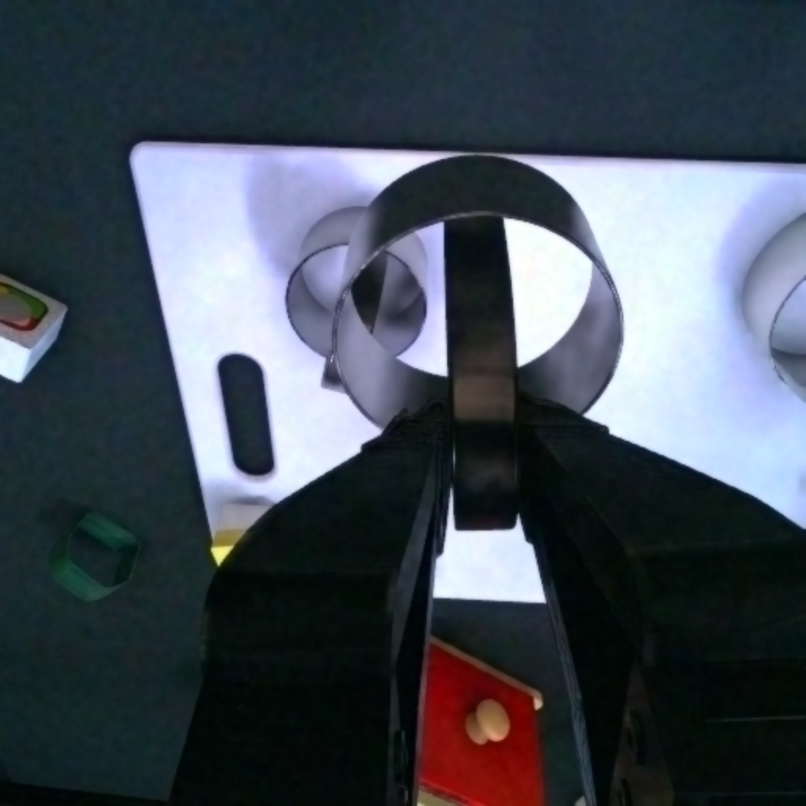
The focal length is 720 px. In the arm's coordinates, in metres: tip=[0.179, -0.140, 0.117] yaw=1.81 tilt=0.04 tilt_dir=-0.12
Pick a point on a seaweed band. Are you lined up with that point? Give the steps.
Seaweed band: pixel (87, 592)
Where the gripper would land: (460, 136)
Error right in the picture ≈ -0.215 m
Error up in the picture ≈ -0.231 m
Picture right, in the arm's axes = (cos(yaw), sin(yaw)) = (cos(1.81), sin(1.81)) = (-0.237, 0.972)
Picture up, in the arm's axes = (-sin(yaw), cos(yaw)) = (-0.972, -0.237)
Move = error right × picture right + error up × picture up = -0.215 × (-0.237, 0.972) + (-0.231) × (-0.972, -0.237) = (0.275, -0.154) m
New position = tip + move = (0.179, -0.140) + (0.275, -0.154) = (0.454, -0.294) m
Distance to move = √(0.275² + (-0.154)²) = 0.315 m
Lined up (within 0.02 m)? 0.315 ≥ 0.02, so no
